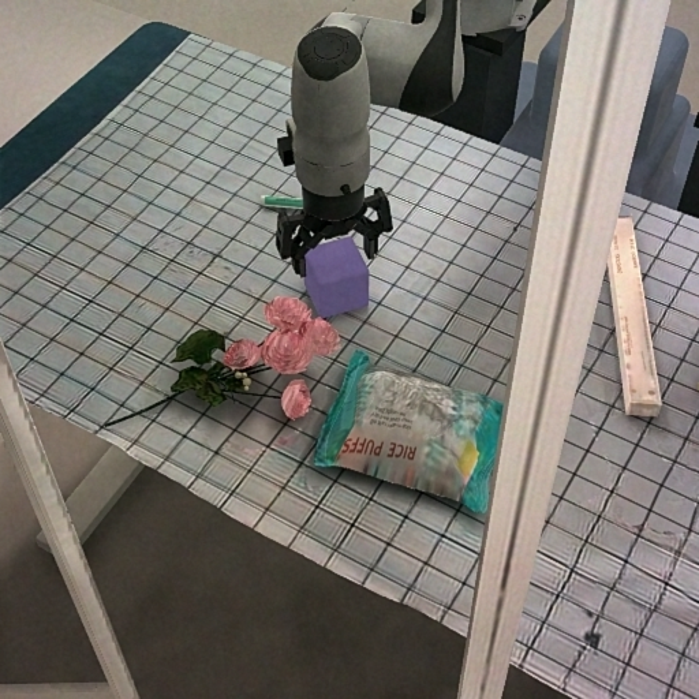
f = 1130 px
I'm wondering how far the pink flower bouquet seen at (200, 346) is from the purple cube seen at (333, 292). 18 cm
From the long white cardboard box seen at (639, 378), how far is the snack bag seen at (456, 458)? 26 cm
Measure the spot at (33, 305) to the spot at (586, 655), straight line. 83 cm
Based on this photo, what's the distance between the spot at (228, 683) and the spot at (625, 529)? 85 cm
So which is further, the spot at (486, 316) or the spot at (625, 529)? The spot at (486, 316)
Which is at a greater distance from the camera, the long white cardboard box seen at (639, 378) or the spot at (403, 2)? The spot at (403, 2)
